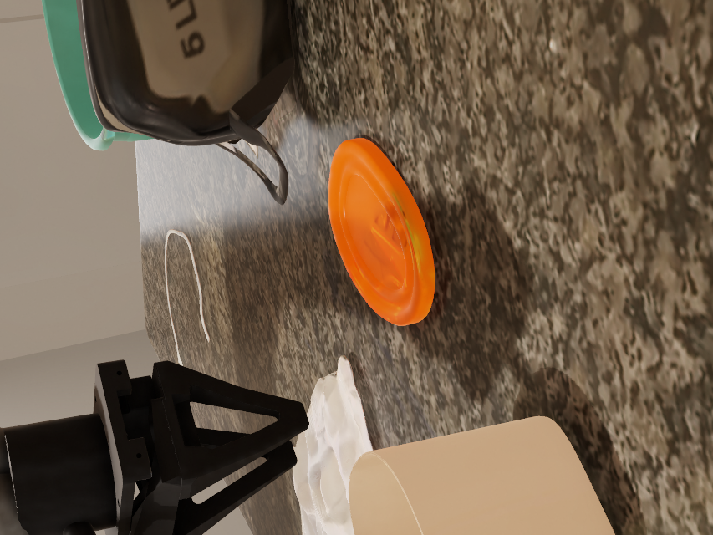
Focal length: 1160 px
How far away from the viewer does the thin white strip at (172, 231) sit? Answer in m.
1.194 m
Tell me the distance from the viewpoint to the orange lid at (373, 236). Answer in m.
0.729 m
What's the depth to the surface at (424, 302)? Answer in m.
0.684 m
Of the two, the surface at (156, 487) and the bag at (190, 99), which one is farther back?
the bag at (190, 99)
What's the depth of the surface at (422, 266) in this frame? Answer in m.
0.673 m
